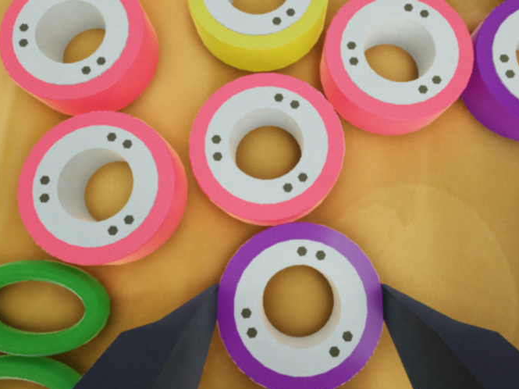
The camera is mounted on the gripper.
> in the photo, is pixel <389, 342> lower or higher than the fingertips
lower
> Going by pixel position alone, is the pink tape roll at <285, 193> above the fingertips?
yes
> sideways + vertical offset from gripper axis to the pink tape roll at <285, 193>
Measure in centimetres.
0.5 to the left, then 3.1 up
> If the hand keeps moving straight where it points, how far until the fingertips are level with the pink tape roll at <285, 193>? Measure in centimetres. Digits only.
0.6
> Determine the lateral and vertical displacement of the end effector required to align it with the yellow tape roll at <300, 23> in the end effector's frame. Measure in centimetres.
0.1 to the right, then 8.8 up
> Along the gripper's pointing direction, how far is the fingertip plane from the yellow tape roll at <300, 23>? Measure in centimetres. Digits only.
3.1
